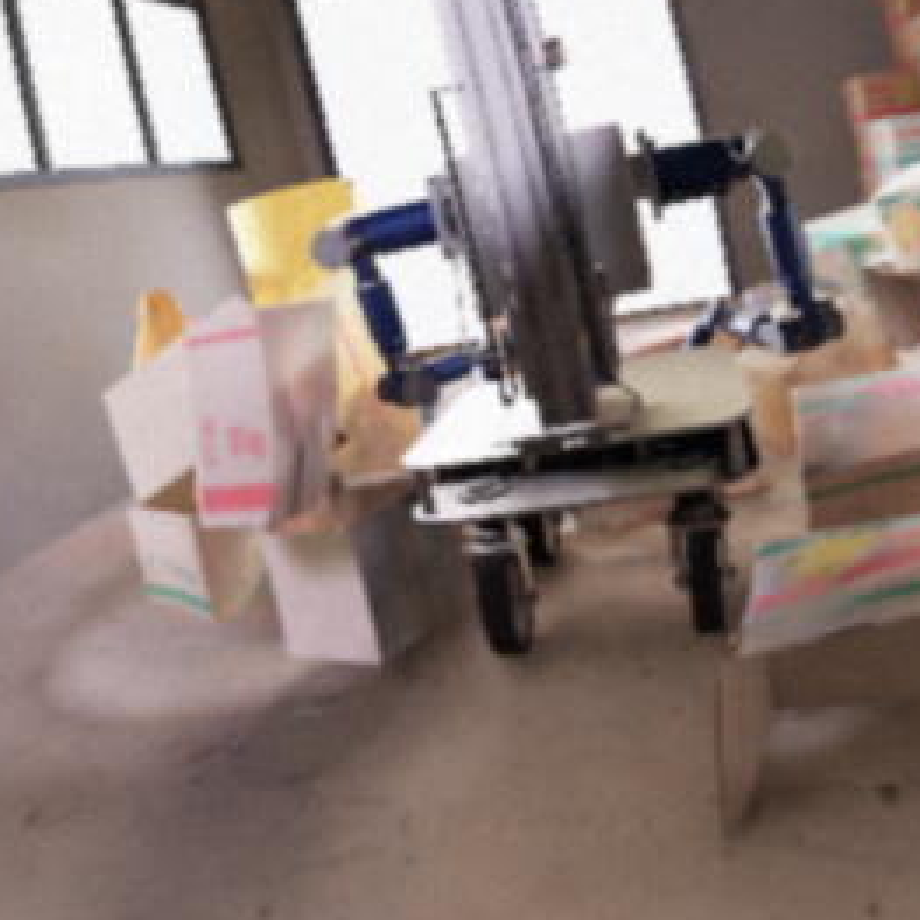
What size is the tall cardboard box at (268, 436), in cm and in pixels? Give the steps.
True span ≈ 31.4 cm
Endpoints: (258, 308), (276, 522)
Span in the image = √((276 - 258)² + (522 - 308)²) = 215 px
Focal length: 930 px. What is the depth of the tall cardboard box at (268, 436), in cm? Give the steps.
Distance = focal length × true span / span in the image = 930 × 31.4 / 215 = 135.8 cm
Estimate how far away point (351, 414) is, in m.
2.174
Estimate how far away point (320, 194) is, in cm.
215.8
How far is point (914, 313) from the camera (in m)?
2.324
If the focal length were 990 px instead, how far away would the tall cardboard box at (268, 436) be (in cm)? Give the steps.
Distance = focal length × true span / span in the image = 990 × 31.4 / 215 = 144.6 cm
